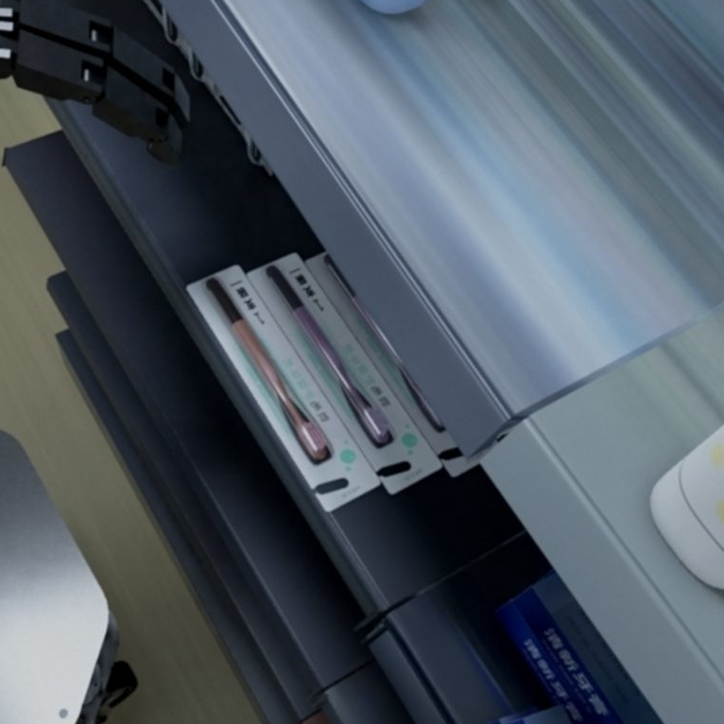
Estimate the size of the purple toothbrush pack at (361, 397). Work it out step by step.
Physical size ≈ 23.0 cm
Edges: (271, 262), (417, 481)
Apparent size = sqrt((417 - 271)^2 + (481 - 262)^2) = 263 px
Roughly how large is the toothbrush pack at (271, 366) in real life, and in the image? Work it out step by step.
Physical size ≈ 22.9 cm
Edges: (214, 274), (354, 498)
Apparent size = sqrt((354 - 214)^2 + (498 - 274)^2) = 264 px
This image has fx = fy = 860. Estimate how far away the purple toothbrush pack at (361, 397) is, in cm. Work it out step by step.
Distance = focal length * physical size / apparent size = 860 * 23.0 / 263 = 75.2 cm
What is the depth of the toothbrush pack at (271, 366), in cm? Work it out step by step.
Distance = focal length * physical size / apparent size = 860 * 22.9 / 264 = 74.6 cm
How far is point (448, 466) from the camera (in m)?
0.71
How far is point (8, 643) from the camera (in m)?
1.17
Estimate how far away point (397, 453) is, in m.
0.71
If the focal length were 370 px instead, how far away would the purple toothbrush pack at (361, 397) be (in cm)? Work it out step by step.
Distance = focal length * physical size / apparent size = 370 * 23.0 / 263 = 32.4 cm
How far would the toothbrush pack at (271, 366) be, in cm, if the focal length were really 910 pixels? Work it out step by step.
Distance = focal length * physical size / apparent size = 910 * 22.9 / 264 = 78.9 cm
